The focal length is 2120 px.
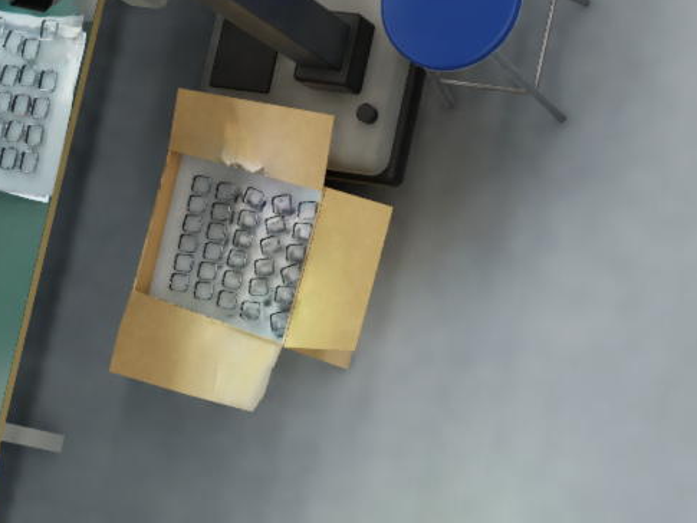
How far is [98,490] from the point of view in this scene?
15.800ft

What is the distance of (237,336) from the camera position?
4369mm

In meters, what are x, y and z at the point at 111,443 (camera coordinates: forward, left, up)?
(4.826, 0.538, -0.412)

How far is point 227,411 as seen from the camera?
4.721 m

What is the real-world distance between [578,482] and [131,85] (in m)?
1.452

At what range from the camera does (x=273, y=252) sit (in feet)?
14.534

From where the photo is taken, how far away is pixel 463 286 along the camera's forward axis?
4.548 metres

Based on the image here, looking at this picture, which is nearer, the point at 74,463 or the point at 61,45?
the point at 61,45

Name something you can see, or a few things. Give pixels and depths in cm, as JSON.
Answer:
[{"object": "pale sheet", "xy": [71, 53], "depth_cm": 421.4}]

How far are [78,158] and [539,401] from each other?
4.270ft

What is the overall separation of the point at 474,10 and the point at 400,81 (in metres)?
0.363

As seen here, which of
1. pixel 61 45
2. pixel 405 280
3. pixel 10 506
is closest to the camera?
pixel 61 45

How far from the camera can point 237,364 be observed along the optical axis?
14.268 ft

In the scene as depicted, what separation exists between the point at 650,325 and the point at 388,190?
2.218 ft

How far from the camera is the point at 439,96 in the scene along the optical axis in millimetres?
4657

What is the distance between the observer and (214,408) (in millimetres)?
4735

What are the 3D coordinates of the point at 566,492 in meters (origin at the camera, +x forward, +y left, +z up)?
(4.368, -0.450, -0.475)

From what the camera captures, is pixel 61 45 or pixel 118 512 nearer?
pixel 61 45
